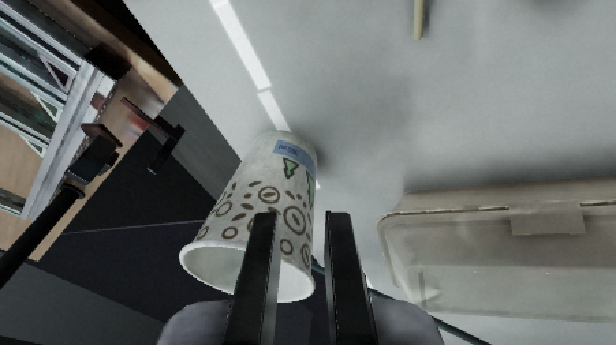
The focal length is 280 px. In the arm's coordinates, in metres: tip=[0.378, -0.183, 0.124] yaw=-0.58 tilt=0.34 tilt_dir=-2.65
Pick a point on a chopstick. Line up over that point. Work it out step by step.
Chopstick: at (418, 3)
Going straight down, the gripper lands at: (343, 37)
Offset right in the picture ≈ 0.035 m
Offset up in the picture ≈ 0.024 m
Picture right, in the arm's axes = (cos(yaw), sin(yaw)) = (cos(-0.58), sin(-0.58)) = (0.836, -0.548)
Picture up, in the arm's axes = (-sin(yaw), cos(yaw)) = (0.548, 0.836)
Move = offset right × picture right + offset up × picture up = 0.035 × (0.836, -0.548) + 0.024 × (0.548, 0.836) = (0.042, 0.001) m
Goal = tip + move = (0.378, -0.183) + (0.042, 0.001) = (0.420, -0.182) m
Length of the move = √(0.042² + 0.001²) = 0.042 m
Lined up to begin with (within 0.02 m)? 0.042 ≥ 0.02, so no
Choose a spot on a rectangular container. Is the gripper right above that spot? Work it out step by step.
Rectangular container: at (585, 261)
Going straight down, the gripper lands at: (343, 37)
Offset right in the picture ≈ 0.169 m
Offset up in the picture ≈ -0.094 m
Picture right, in the arm's axes = (cos(yaw), sin(yaw)) = (cos(-0.58), sin(-0.58)) = (0.836, -0.548)
Picture up, in the arm's axes = (-sin(yaw), cos(yaw)) = (0.548, 0.836)
Move = offset right × picture right + offset up × picture up = 0.169 × (0.836, -0.548) + (-0.094) × (0.548, 0.836) = (0.090, -0.171) m
Goal = tip + move = (0.378, -0.183) + (0.090, -0.171) = (0.468, -0.354) m
Length of the move = √(0.090² + (-0.171)²) = 0.193 m
Lined up (within 0.02 m)? 0.193 ≥ 0.02, so no
